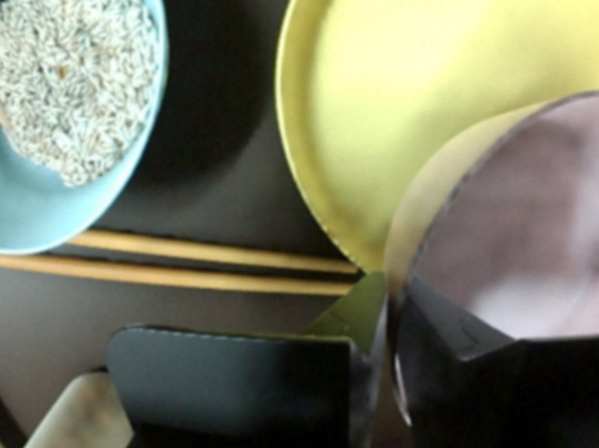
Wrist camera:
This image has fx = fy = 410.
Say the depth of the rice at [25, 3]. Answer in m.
0.122 metres
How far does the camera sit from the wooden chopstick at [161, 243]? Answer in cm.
16.2 centimetres
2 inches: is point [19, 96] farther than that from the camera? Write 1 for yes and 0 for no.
1
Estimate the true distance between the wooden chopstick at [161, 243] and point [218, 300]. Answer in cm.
3.8 centimetres
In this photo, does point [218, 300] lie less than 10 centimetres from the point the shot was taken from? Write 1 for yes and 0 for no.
0
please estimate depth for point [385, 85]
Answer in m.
0.150 metres
